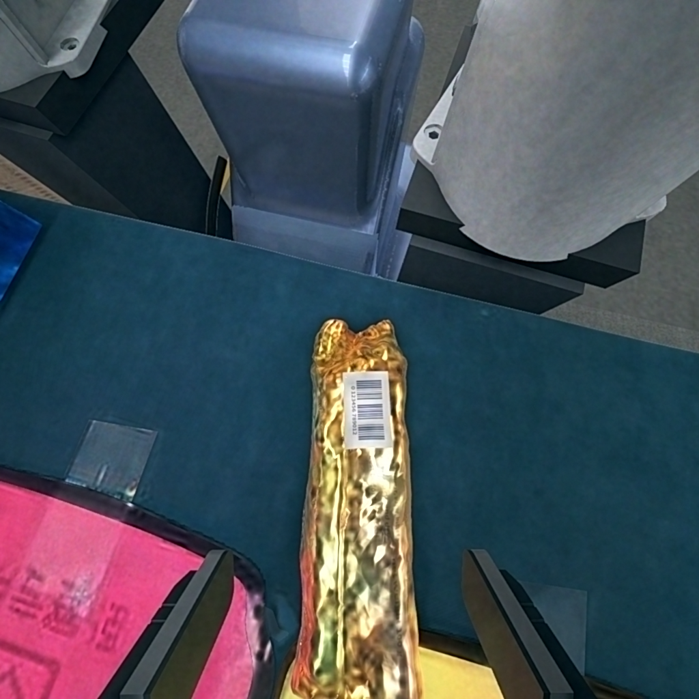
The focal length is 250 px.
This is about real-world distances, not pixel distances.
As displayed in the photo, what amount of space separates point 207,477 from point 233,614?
3.13 inches

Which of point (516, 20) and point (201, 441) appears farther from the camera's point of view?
point (201, 441)

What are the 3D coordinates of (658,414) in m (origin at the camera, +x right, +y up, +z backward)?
(0.213, -0.044, -0.169)

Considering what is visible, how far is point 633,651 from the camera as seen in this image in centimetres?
14.2

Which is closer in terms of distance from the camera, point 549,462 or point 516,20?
point 516,20

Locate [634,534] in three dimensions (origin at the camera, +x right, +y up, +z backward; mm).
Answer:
(179, -116, -154)

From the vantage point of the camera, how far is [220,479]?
16.7 cm

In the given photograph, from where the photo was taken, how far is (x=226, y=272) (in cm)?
19.9

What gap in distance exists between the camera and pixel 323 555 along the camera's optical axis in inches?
4.36

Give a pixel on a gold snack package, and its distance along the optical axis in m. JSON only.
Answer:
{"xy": [366, 403], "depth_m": 0.132}

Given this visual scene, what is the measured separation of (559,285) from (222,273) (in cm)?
26.9

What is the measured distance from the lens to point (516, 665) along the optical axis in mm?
62

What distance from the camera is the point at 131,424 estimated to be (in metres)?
0.18

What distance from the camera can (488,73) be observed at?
0.13 metres

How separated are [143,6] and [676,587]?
664 millimetres

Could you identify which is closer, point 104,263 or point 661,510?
point 661,510

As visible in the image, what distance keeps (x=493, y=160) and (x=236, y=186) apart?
0.39 metres

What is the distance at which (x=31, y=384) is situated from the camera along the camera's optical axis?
0.602 feet
